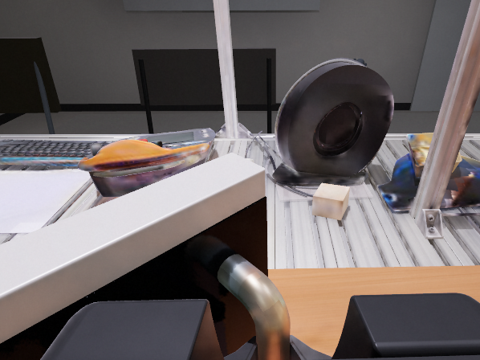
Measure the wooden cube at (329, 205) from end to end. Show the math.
True span ≈ 5.8 cm
Opposite edges: (328, 217), (332, 185)
Span in the image = √((332 - 328)² + (217 - 185)²) = 32 px
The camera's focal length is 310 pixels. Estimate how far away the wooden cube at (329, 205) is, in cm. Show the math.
Depth = focal length × true span / span in the image = 310 × 5.8 / 32 = 56.2 cm
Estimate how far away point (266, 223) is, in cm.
13.9
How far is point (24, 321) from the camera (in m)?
0.079
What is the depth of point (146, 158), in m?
0.507
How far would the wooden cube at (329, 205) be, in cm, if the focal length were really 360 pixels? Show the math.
Depth = focal length × true span / span in the image = 360 × 5.8 / 32 = 65.2 cm
